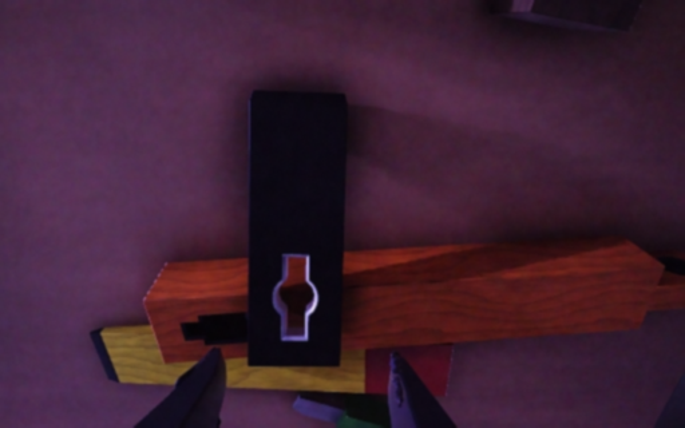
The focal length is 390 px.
End to end, the black flat bar spans about three inches.
The estimated width of the black flat bar is one inch.
Relative to the camera, the beam at (550, 298) sits at a depth of five inches.
The estimated distance from the beam at (550, 298) to the black flat bar at (284, 165) is four inches.
